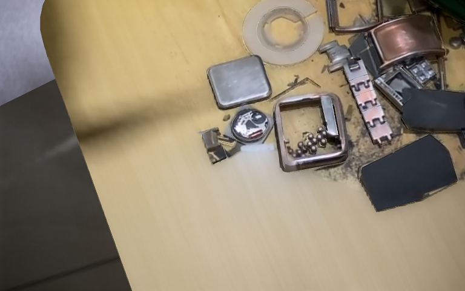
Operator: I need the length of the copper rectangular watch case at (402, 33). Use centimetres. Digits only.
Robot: 4.2
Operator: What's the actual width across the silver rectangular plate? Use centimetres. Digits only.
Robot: 3.4
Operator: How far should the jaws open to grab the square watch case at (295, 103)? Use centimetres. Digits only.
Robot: 3.9
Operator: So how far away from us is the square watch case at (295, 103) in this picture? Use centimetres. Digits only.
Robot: 110.2
